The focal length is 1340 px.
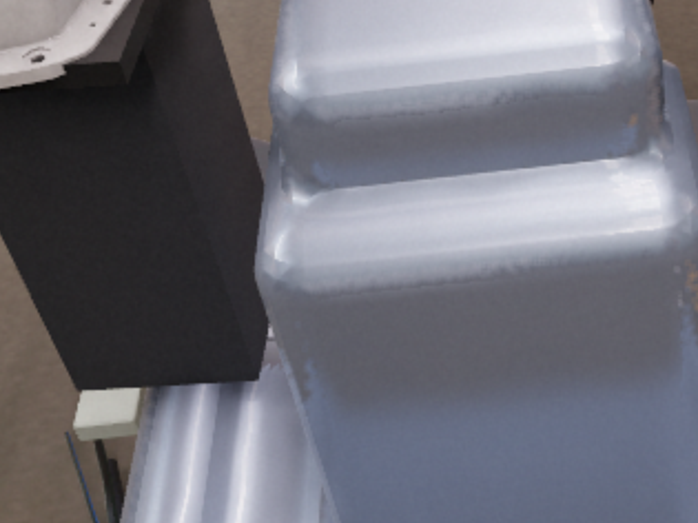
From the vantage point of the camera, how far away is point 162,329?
3.317ft

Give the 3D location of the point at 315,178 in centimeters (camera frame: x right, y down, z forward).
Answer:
(-1.7, -4.4, 72.2)

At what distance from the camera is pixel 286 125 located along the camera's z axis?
0.705 metres

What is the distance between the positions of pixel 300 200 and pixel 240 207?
0.968 ft

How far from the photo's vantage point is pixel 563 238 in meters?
0.687

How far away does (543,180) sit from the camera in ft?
2.313

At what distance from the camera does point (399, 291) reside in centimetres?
70.6

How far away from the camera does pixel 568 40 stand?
0.673m

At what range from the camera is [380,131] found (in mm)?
697

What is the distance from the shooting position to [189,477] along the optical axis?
99.0cm

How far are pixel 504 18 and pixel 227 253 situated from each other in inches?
13.93

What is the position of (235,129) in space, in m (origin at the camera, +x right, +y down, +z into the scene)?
(-0.082, -0.099, 1.021)

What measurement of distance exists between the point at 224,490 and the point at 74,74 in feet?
1.169

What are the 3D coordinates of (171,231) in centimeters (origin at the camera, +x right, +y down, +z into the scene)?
(-11.8, -2.1, 94.1)

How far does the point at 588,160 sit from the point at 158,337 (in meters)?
0.425

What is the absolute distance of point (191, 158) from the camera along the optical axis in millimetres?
915

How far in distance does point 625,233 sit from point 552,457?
17.7 cm
